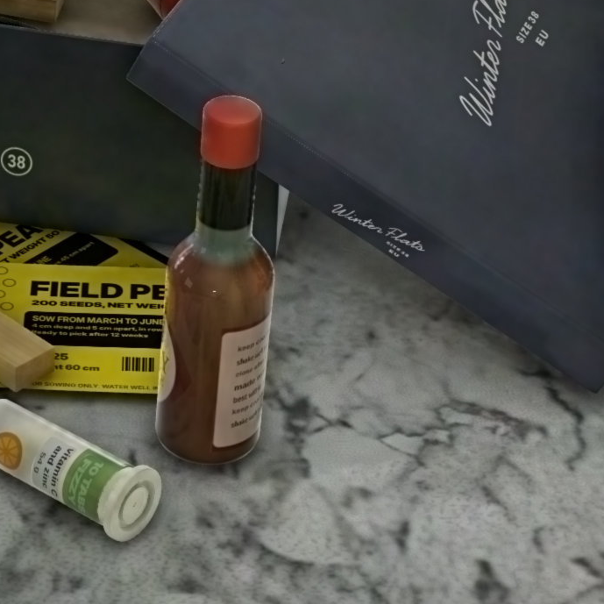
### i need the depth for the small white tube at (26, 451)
1.25 m

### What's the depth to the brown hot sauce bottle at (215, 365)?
1.26 m

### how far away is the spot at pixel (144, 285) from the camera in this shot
1.40 m

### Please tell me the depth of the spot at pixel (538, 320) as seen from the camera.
1.34 m

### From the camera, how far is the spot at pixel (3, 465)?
1.26 m

